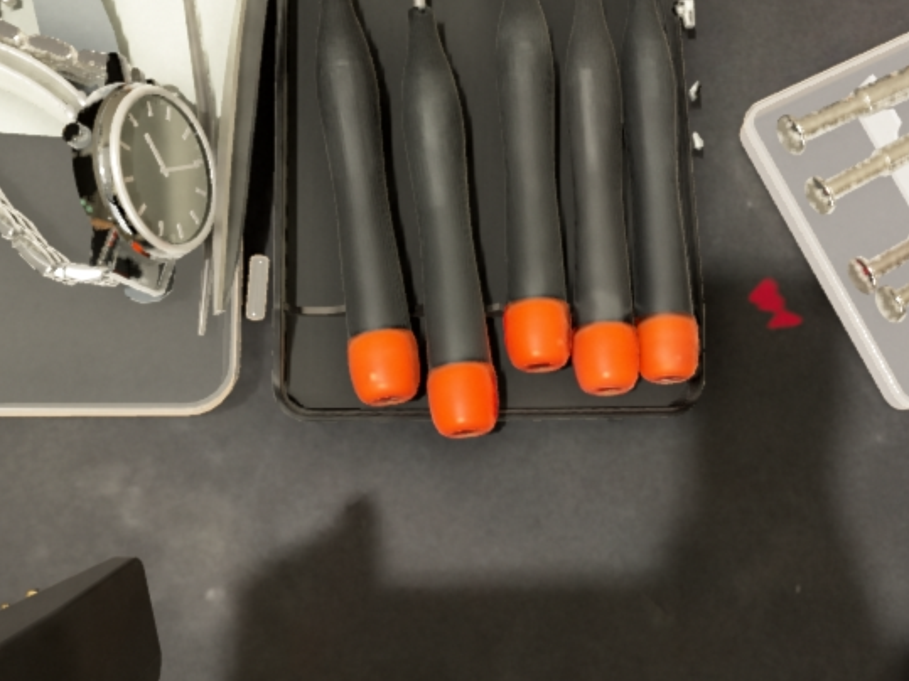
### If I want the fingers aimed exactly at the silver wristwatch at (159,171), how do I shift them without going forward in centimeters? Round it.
left 7 and up 2

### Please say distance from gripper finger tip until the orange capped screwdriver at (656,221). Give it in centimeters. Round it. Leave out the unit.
10

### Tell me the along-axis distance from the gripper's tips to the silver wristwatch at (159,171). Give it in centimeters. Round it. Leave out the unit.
8

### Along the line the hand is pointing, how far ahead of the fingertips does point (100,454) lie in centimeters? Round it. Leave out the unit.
7

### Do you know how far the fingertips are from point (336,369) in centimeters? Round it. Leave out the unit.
10

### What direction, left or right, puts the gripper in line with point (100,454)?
left

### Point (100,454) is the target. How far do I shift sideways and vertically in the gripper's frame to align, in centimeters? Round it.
left 8 and down 2

